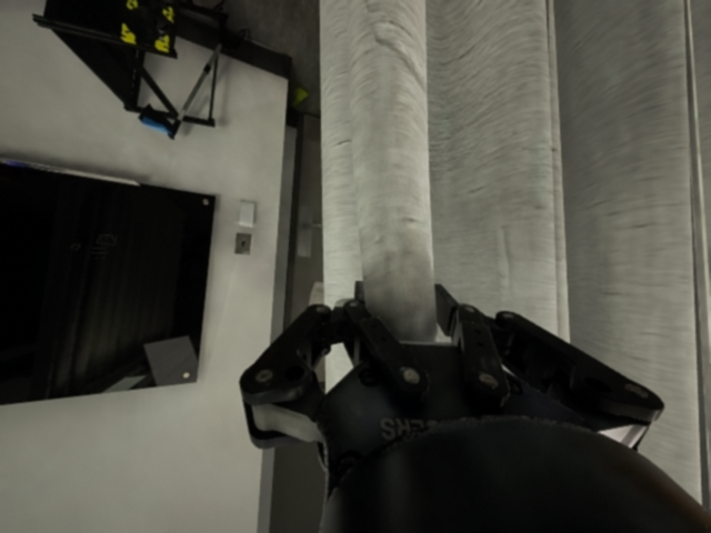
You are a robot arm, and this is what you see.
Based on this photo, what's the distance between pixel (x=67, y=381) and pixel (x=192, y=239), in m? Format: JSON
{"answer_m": 0.697}
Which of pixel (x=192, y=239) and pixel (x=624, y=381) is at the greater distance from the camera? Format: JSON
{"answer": "pixel (x=192, y=239)"}
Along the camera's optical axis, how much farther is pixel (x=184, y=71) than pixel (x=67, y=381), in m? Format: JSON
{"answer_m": 0.273}
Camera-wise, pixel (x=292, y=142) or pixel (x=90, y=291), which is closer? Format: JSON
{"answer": "pixel (x=90, y=291)"}
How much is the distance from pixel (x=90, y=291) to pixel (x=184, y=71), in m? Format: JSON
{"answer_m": 1.153}
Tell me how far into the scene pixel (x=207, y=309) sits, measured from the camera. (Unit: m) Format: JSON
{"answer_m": 1.040}
